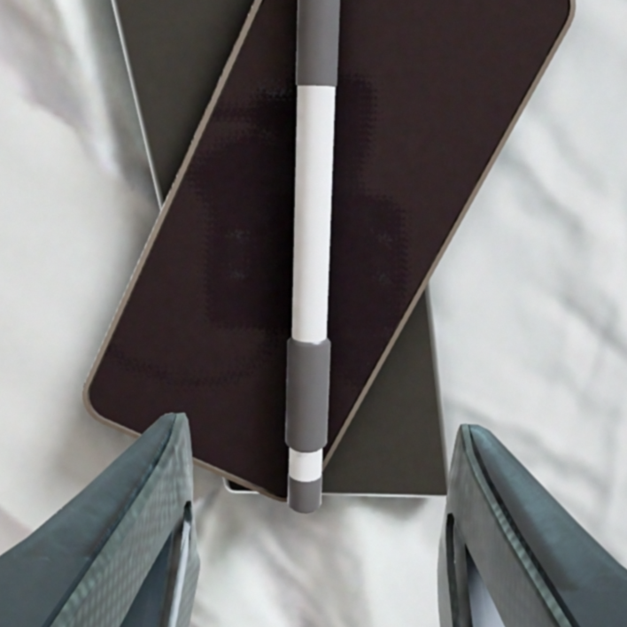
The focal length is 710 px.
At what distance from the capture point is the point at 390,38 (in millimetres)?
176

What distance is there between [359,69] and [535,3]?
4.5 centimetres

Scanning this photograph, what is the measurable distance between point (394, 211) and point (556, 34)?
0.192ft

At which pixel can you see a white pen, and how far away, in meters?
[315,383], 0.188 meters

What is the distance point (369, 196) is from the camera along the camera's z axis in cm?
18.6

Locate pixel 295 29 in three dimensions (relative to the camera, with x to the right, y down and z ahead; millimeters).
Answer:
(-4, -70, 175)

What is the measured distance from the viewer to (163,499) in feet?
0.27

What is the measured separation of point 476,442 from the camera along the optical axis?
0.09 metres

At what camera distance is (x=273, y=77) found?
0.18m

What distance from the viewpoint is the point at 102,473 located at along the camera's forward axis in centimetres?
8.1

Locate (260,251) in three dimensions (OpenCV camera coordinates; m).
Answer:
(-0.014, -0.017, 0.190)

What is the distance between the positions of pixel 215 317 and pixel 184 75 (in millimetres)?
64

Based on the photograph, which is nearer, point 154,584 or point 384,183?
point 154,584

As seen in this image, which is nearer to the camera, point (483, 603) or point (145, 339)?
point (483, 603)

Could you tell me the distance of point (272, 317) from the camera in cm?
19.5

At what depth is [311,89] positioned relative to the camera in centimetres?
17.0

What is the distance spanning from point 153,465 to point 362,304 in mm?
117

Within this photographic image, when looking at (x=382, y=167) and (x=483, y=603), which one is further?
(x=382, y=167)
